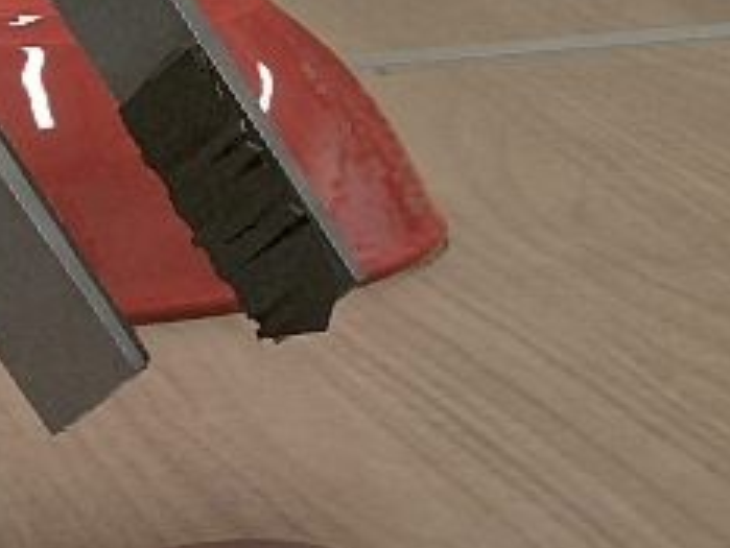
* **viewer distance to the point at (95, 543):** 113.3cm
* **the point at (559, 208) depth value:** 141.2cm
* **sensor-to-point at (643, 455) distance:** 117.6cm
